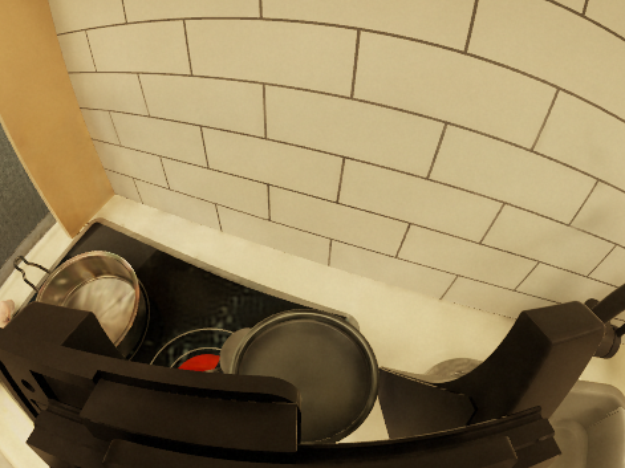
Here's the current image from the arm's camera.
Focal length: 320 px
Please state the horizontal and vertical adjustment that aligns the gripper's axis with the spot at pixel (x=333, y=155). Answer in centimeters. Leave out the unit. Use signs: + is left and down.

(-1.6, -9.4)

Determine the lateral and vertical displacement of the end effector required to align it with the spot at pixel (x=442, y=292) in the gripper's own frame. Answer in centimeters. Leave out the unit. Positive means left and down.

(-11.1, 1.2)

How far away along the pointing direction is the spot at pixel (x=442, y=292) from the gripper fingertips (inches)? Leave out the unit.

3.5

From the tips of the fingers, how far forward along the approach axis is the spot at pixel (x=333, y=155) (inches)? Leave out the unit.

3.0

